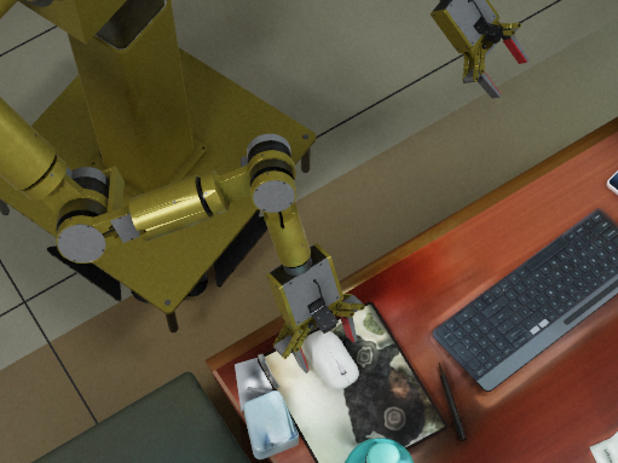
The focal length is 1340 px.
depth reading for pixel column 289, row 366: 2.11 m
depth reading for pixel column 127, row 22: 2.23 m
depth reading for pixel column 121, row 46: 2.27 m
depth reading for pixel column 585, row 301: 2.14 m
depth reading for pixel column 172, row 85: 2.49 m
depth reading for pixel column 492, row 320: 2.13 m
